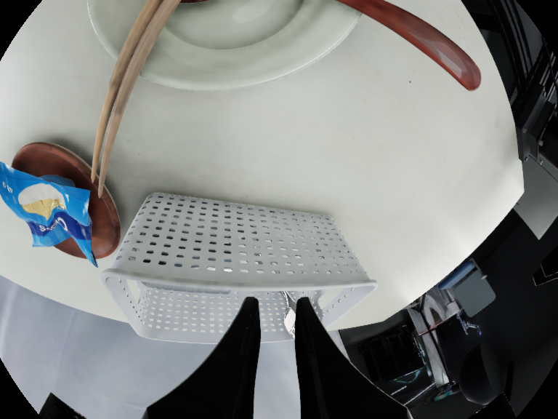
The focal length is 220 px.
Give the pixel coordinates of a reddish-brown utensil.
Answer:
(472, 77)

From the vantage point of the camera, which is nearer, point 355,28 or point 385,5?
point 385,5

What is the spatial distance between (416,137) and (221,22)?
0.196 meters

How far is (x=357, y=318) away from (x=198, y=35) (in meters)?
0.704

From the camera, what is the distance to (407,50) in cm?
12.0

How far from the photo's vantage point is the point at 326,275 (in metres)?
0.158

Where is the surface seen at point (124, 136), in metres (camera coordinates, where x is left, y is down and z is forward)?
(0.118, -0.056, 0.131)

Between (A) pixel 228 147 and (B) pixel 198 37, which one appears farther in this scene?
(A) pixel 228 147

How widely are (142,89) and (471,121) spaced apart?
1.081 feet

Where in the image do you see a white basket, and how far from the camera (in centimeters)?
(293,244), 17.4 centimeters

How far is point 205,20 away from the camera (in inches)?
3.50

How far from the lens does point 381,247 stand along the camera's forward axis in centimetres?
30.3

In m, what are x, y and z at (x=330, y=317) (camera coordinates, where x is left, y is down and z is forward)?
(-0.058, 0.123, 0.223)

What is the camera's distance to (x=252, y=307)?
0.278 ft

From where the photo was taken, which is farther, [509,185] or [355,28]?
[509,185]

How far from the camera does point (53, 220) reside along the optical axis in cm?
12.0

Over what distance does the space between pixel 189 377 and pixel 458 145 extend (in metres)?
0.311

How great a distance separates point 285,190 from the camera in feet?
0.647

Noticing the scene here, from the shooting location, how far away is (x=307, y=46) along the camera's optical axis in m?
0.079
